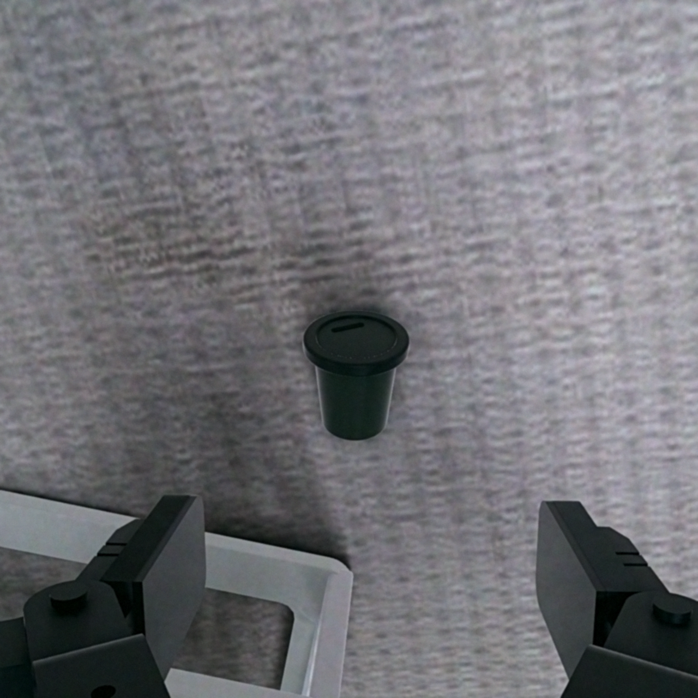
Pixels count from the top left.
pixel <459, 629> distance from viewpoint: 26.4 cm
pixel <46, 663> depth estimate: 8.2 cm
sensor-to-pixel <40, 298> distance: 23.2 cm
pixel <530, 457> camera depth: 23.8 cm
